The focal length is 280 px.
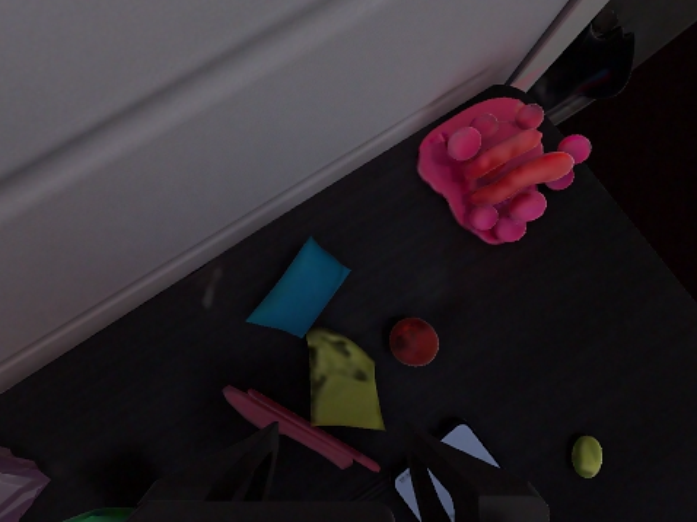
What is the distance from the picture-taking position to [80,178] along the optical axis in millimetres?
90

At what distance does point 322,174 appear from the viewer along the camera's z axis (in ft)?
0.643

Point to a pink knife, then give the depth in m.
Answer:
[250,410], 0.198 m

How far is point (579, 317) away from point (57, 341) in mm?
376

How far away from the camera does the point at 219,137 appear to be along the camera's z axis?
110 millimetres

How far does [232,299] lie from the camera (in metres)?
0.209

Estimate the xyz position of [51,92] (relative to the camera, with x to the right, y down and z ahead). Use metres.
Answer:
(-0.072, -0.041, 0.066)

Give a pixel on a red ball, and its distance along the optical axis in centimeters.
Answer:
(417, 347), 18.3 centimeters

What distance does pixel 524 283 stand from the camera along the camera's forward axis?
0.717ft

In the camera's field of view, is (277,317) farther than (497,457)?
No

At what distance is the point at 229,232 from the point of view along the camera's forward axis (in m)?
0.191

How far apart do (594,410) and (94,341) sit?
0.374 meters

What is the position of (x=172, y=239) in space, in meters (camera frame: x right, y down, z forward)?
(-0.100, -0.012, 0.156)

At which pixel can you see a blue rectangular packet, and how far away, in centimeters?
(302, 302), 17.9 centimeters

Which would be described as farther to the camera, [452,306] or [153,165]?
[452,306]

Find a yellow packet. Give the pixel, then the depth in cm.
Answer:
(346, 382), 18.7 cm

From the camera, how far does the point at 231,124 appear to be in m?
0.107

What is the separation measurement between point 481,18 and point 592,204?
170mm

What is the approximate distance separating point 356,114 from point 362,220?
8.2cm

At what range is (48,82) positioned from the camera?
0.064 m

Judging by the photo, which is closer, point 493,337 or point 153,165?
point 153,165
